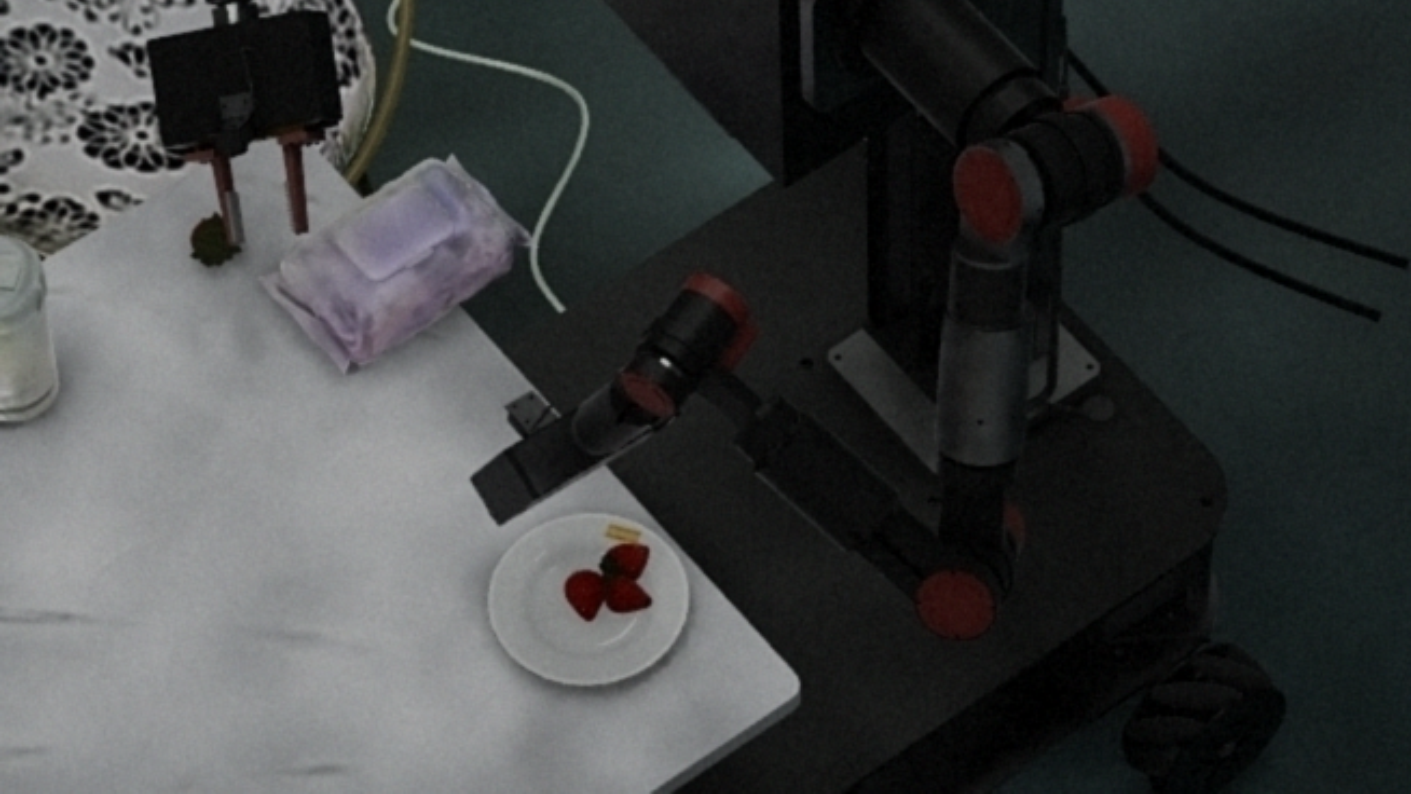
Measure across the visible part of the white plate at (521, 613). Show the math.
Actual span ≈ 15.7 cm
Edge pixels: (487, 599), (689, 599)
Span in the image = 689 - 487 = 202 px
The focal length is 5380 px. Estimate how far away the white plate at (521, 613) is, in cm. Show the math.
Distance from the camera = focal length * actual span / span in the image = 5380 * 15.7 / 202 = 418.1 cm
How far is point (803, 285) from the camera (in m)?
4.904
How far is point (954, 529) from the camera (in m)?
3.971
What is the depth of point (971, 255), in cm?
384.3
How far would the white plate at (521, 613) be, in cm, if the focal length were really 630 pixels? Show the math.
Distance from the camera = focal length * actual span / span in the image = 630 * 15.7 / 202 = 49.0 cm
